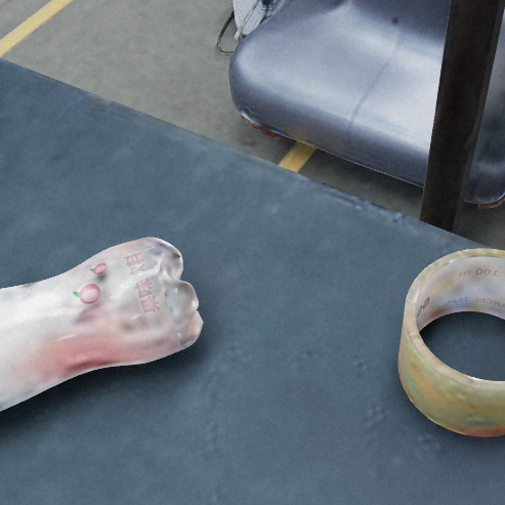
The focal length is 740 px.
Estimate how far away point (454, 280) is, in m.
0.42
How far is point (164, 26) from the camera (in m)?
1.86
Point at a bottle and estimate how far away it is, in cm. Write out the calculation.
Position in the image: (58, 314)
Opposite edges: (37, 281), (70, 378)
Span in pixels = √((70 - 37)² + (378 - 281)²) = 102 px
Actual span ≈ 5.4 cm
Depth = focal length · actual span / span in pixels = 740 · 5.4 / 102 = 39.2 cm
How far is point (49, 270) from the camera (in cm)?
47.1
